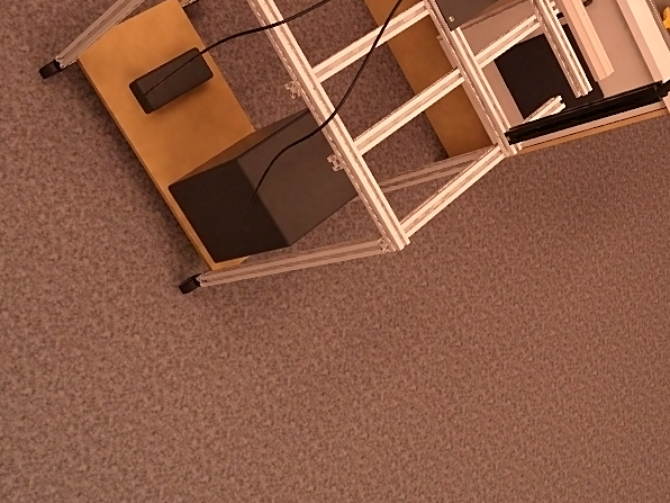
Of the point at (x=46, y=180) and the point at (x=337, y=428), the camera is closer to the point at (x=46, y=180).
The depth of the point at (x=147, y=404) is 1.64 m.
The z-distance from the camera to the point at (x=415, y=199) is 2.02 m.
